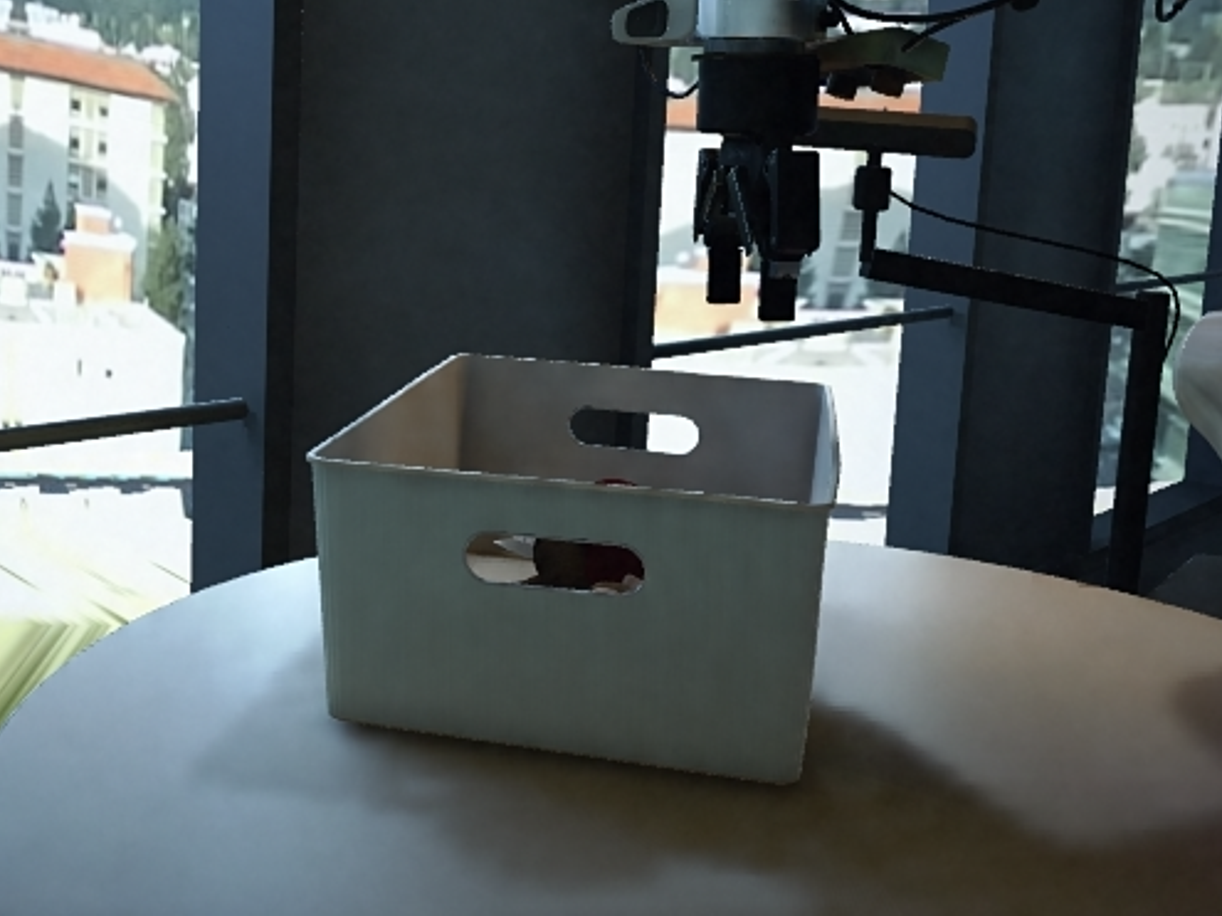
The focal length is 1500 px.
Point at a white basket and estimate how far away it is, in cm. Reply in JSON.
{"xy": [672, 690], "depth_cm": 81.1}
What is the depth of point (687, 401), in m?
1.15
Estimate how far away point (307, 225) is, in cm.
251.0
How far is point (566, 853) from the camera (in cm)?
73.0
